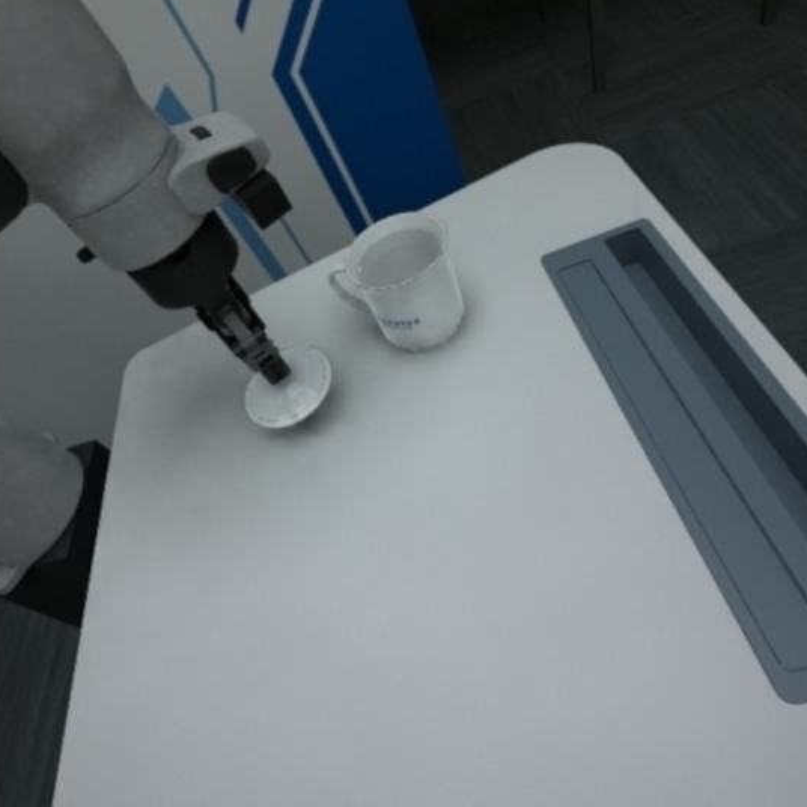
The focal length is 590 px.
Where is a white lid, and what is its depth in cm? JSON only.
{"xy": [303, 401], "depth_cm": 50.8}
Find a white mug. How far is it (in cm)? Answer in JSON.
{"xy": [419, 313], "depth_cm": 50.3}
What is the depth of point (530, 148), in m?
1.832
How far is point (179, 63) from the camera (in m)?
0.772
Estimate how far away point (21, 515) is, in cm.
57.4
